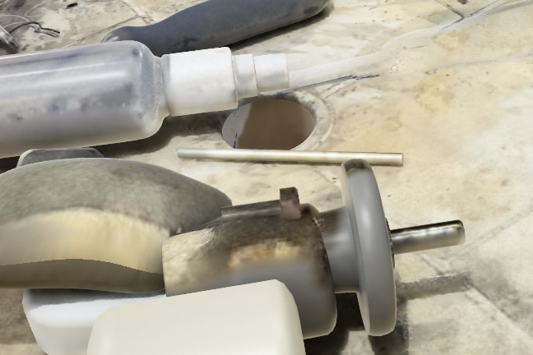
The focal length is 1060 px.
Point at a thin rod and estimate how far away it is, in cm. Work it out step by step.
Pixel: (278, 157)
Edges: (177, 152), (403, 158)
Size in the image = sqrt((403 - 177)**2 + (158 - 152)**2) = 226 px
Physical size ~ 9.5 cm
Distance = focal length * physical size / size in the image = 1060 * 9.5 / 226 = 44.6 cm
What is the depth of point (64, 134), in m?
0.44
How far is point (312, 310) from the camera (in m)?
0.34
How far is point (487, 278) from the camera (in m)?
0.38
